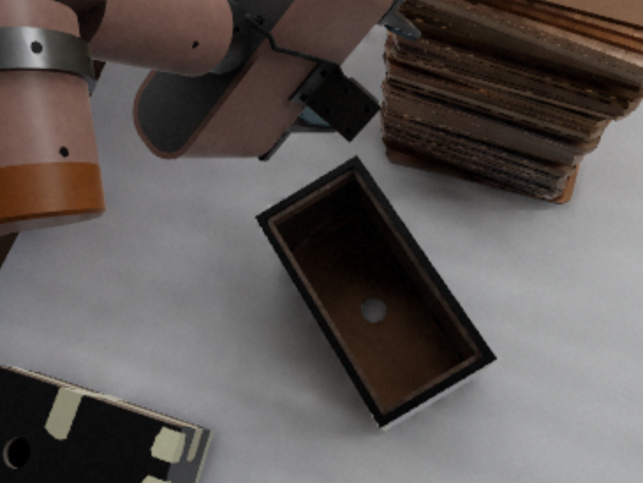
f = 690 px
Query: Check the photo: how much farther is the surface at (541, 346) than the taped black box at (108, 448)?
A. 91 mm
B. 189 mm
Result: A.
Query: How far is the taped black box at (108, 448) located from the stack panel at (566, 36)?
A. 710 mm
B. 494 mm
Result: B.
Query: Which is nearer in depth, the stack panel at (566, 36) or the surface at (235, 198)?
A. the surface at (235, 198)
B. the stack panel at (566, 36)
Result: B.
Query: Looking at this photo, what's the depth of the surface at (557, 69)?
A. 757 mm
B. 528 mm
Result: B.
Query: is the surface at (494, 260) further away than 2000 mm from cam
A. Yes
B. No
Result: B.
